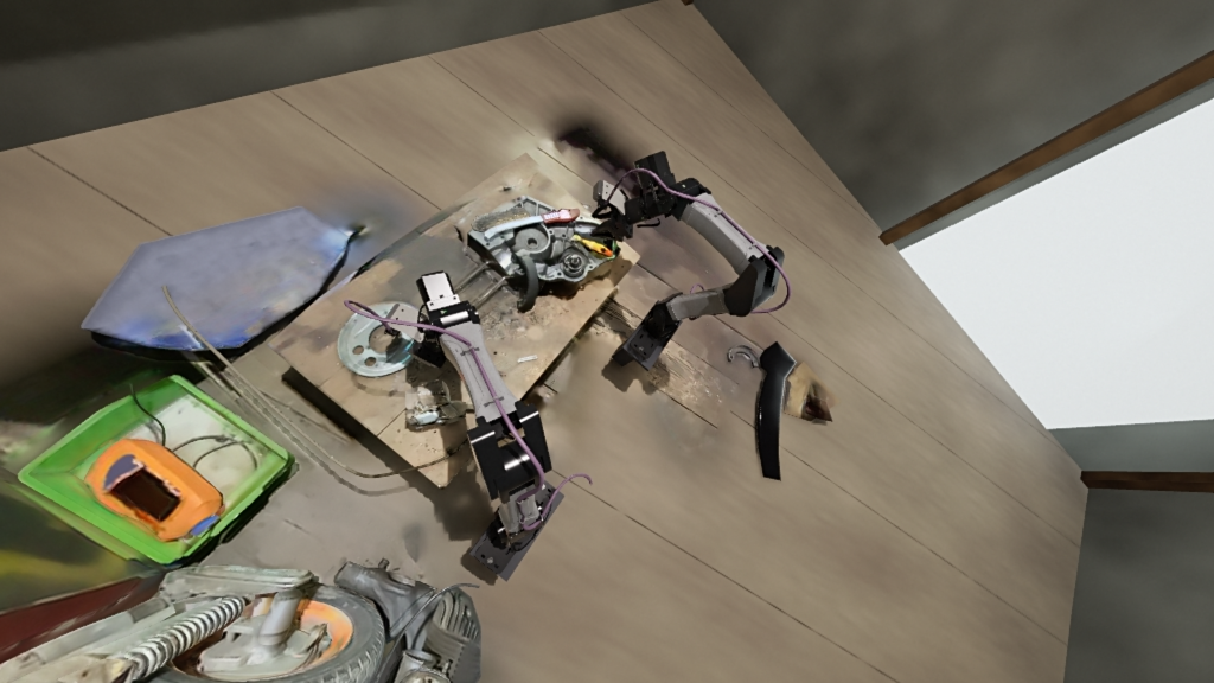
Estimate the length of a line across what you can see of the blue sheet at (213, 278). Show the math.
Physical size ≈ 31.3 cm
Endpoints: (202, 228), (230, 348)
Size in pixels = √((230 − 202)² + (348 − 228)²) = 123 px
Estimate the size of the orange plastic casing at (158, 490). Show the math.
Physical size ≈ 25.2 cm
Endpoints: (102, 454), (205, 520)
Size in pixels = √((205 − 102)² + (520 − 454)²) = 122 px
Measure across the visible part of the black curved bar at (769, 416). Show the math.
Physical size ≈ 56.4 cm
Endpoints: (762, 475), (779, 344)
Size in pixels = √((779 − 762)² + (475 − 344)²) = 132 px
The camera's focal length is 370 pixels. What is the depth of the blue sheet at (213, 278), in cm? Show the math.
Distance from the camera = focal length × physical size / size in pixels = 370 × 31.3 / 123 = 94.2 cm
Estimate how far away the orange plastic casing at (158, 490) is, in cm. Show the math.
Distance from the camera = focal length × physical size / size in pixels = 370 × 25.2 / 122 = 76.4 cm
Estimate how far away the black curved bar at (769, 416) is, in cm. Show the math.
Distance from the camera = focal length × physical size / size in pixels = 370 × 56.4 / 132 = 158.1 cm
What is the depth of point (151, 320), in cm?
83.4
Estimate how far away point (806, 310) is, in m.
1.815
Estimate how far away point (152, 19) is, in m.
0.918
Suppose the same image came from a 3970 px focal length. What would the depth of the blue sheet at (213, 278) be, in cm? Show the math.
Distance from the camera = focal length × physical size / size in pixels = 3970 × 31.3 / 123 = 1010.3 cm
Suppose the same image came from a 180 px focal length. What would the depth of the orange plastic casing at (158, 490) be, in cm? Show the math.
Distance from the camera = focal length × physical size / size in pixels = 180 × 25.2 / 122 = 37.2 cm
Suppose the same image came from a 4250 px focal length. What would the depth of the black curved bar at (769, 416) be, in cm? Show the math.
Distance from the camera = focal length × physical size / size in pixels = 4250 × 56.4 / 132 = 1815.9 cm
